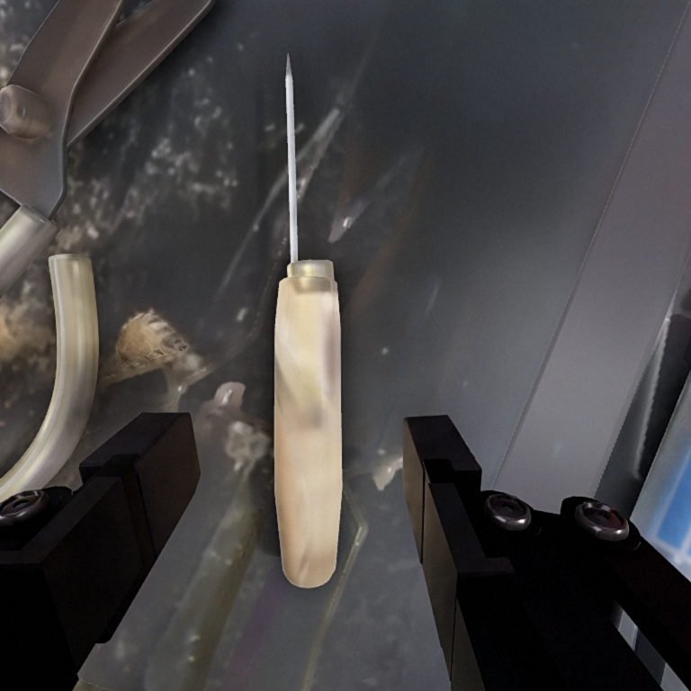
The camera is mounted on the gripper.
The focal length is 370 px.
The camera sees the wood handled awl at pixel (318, 482) at a depth of 10.2 centimetres.
The z-distance from the camera to point (190, 421) is 7.2 centimetres.
The 3D distance between the wood handled awl at pixel (318, 482) and point (374, 63) comes to 13.1 centimetres.
Seen from the camera, point (130, 31) lies at a depth of 11.6 centimetres.
Going straight from point (130, 31) to point (63, 195) covers 5.5 centimetres.
As far as I can tell, point (63, 195) is 11.4 centimetres from the camera.
In camera coordinates, point (410, 690) has a depth of 12.4 centimetres.
